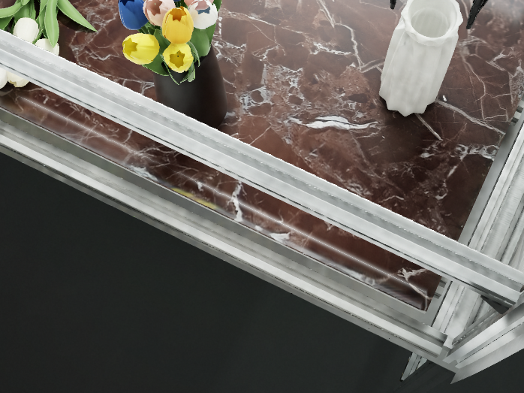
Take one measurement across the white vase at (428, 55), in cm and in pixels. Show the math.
Actual size ≈ 7.9 cm
Opposite edges: (390, 41), (449, 63)
Size in the image = √((449 − 390)² + (63 − 41)²) = 63 px
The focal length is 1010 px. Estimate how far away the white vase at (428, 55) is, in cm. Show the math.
Depth = focal length × actual size ÷ size in the image = 1010 × 7.9 ÷ 63 = 126.7 cm
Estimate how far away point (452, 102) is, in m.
1.43
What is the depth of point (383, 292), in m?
1.35
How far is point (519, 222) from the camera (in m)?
1.42
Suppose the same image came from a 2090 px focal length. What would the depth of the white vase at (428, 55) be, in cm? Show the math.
Depth = focal length × actual size ÷ size in the image = 2090 × 7.9 ÷ 63 = 262.1 cm
